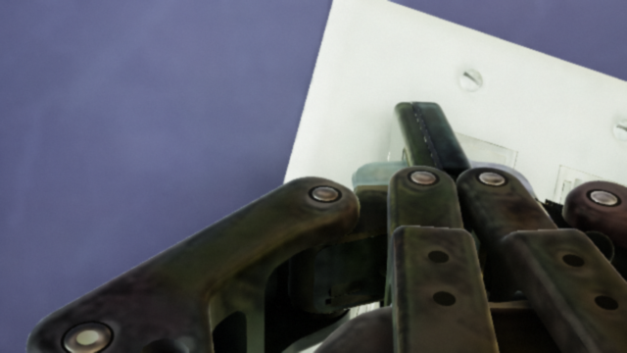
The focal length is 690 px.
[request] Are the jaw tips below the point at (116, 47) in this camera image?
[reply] Yes.
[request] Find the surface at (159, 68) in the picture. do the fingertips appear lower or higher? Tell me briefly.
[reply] The fingertips are lower in the picture.
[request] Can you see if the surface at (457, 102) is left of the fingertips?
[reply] No
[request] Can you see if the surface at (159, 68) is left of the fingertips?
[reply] Yes
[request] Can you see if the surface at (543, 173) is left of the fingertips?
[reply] No
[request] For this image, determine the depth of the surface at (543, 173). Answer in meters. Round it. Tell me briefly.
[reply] 0.18 m, roughly.
